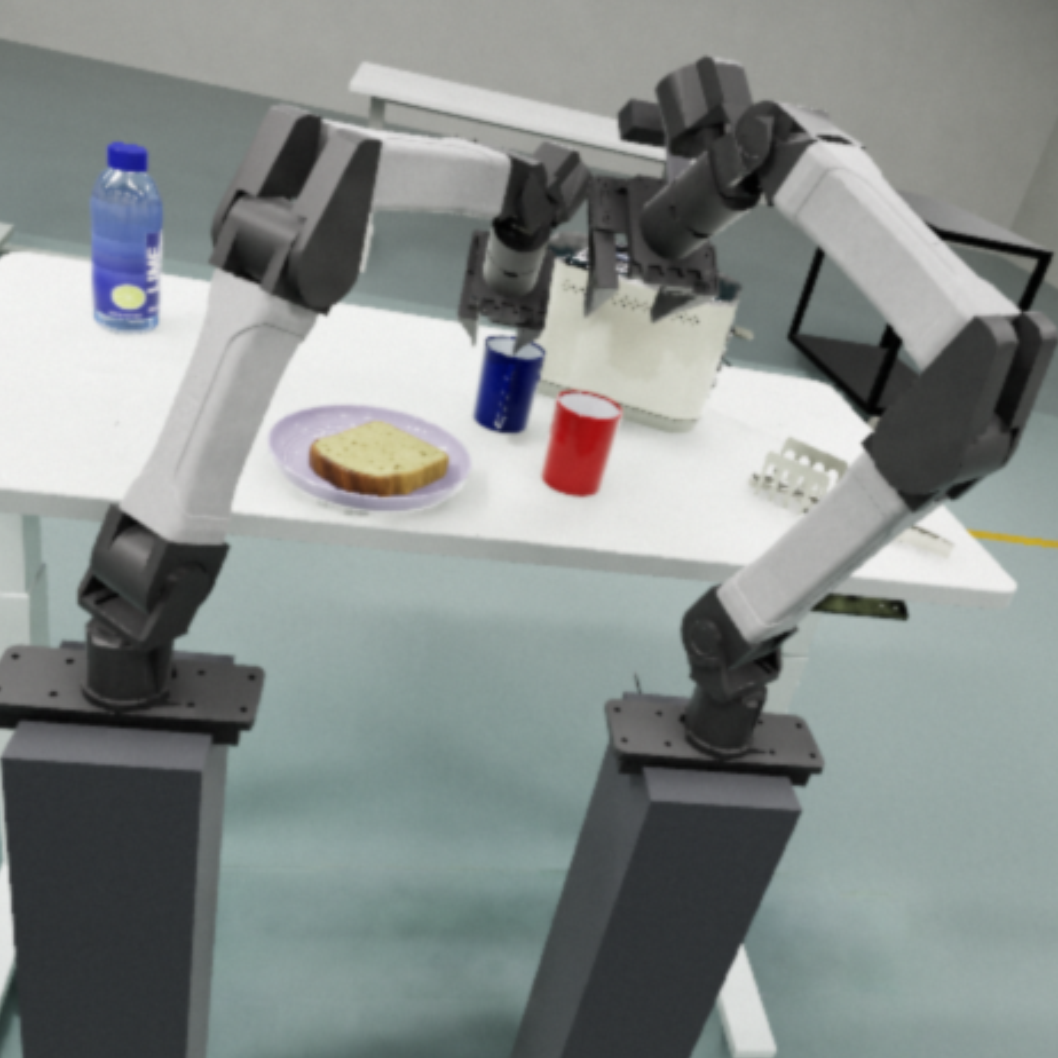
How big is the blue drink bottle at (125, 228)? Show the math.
Physical size ≈ 20.9 cm
Opposite edges: (125, 144), (125, 333)
Apparent size = 333 - 144 = 189 px
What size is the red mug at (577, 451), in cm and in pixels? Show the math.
Physical size ≈ 11.6 cm
Opposite edges: (567, 494), (593, 392)
Apparent size = sqrt((593 - 567)^2 + (494 - 392)^2) = 105 px
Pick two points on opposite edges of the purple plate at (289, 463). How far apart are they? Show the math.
Physical size ≈ 20.1 cm
Opposite edges: (270, 459), (471, 459)
Apparent size = 471 - 270 = 201 px
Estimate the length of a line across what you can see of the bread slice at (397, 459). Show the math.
Physical size ≈ 13.4 cm
Opposite edges: (309, 459), (448, 459)
Apparent size = 448 - 309 = 139 px
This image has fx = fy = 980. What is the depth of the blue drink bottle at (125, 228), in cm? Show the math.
Distance = focal length * physical size / apparent size = 980 * 20.9 / 189 = 108.4 cm
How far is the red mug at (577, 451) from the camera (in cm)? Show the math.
Distance = focal length * physical size / apparent size = 980 * 11.6 / 105 = 108.3 cm
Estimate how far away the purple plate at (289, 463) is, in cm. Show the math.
Distance = focal length * physical size / apparent size = 980 * 20.1 / 201 = 98.0 cm
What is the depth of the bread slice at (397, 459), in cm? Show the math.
Distance = focal length * physical size / apparent size = 980 * 13.4 / 139 = 94.5 cm
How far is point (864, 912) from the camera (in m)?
1.687
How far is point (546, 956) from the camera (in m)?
1.112
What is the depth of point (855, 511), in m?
0.717
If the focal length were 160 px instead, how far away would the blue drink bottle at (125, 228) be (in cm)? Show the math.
Distance = focal length * physical size / apparent size = 160 * 20.9 / 189 = 17.7 cm
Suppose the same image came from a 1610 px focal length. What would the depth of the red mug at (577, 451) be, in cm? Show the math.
Distance = focal length * physical size / apparent size = 1610 * 11.6 / 105 = 177.9 cm
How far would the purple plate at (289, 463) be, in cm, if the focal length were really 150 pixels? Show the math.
Distance = focal length * physical size / apparent size = 150 * 20.1 / 201 = 15.0 cm
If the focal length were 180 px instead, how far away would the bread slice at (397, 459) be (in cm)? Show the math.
Distance = focal length * physical size / apparent size = 180 * 13.4 / 139 = 17.4 cm
